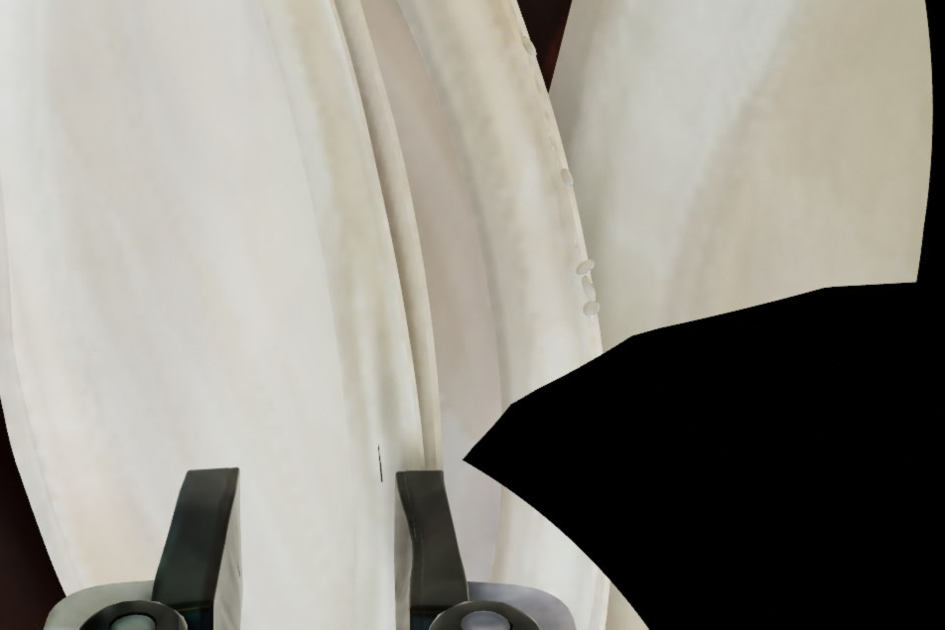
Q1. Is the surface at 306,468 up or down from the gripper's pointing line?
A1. It's down.

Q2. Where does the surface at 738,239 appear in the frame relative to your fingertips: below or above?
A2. In the frame, the surface at 738,239 is above the fingertips.

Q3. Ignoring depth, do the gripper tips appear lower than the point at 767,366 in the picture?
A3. Yes.

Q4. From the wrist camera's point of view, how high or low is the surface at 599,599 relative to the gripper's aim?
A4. 2.1 centimeters down relative to the gripper axis.

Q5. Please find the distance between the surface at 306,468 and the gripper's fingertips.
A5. Something like 6.9 centimeters.

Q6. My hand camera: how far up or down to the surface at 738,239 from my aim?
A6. Estimate: 2.8 centimeters up.

